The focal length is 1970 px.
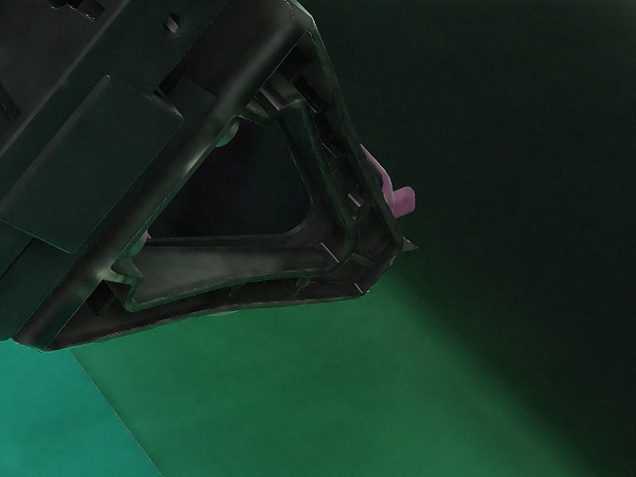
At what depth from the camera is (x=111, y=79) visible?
24.6 cm

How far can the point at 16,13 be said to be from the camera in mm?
255

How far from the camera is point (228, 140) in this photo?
27.8 centimetres

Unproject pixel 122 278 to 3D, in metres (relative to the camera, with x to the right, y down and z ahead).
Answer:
(-0.028, 0.006, 0.281)

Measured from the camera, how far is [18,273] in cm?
27.0

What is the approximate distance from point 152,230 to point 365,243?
0.036 metres

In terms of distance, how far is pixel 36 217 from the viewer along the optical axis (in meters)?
0.254

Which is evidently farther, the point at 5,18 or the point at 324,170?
the point at 324,170

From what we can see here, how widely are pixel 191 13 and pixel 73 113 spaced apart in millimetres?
20

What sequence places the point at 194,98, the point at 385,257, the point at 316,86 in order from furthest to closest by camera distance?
the point at 385,257
the point at 316,86
the point at 194,98

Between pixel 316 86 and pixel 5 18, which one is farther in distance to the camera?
pixel 316 86

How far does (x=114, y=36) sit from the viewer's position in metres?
0.243

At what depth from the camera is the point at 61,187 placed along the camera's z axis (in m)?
0.253

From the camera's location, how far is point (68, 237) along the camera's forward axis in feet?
0.847

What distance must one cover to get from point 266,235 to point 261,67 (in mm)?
57

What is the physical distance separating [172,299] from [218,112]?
0.039 metres

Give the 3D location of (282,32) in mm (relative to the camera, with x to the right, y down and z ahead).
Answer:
(-5, -28, 268)

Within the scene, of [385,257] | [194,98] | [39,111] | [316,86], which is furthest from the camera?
[385,257]

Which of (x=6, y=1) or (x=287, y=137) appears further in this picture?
(x=287, y=137)

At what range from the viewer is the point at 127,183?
0.846ft

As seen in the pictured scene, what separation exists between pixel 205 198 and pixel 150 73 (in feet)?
0.301

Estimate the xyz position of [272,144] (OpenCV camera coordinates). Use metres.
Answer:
(-0.008, -0.017, 0.350)
